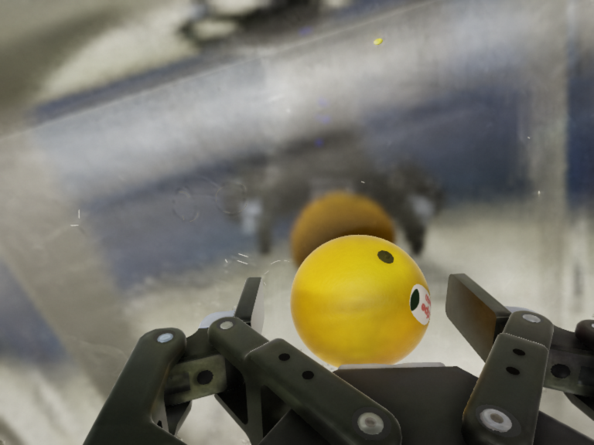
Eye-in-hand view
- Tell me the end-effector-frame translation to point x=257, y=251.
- Left by 4.7 cm, up by 1.1 cm, forward by 1.2 cm
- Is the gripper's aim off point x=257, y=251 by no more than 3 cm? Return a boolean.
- False
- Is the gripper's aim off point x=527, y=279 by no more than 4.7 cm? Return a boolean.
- False
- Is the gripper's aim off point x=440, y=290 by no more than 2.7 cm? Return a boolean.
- False
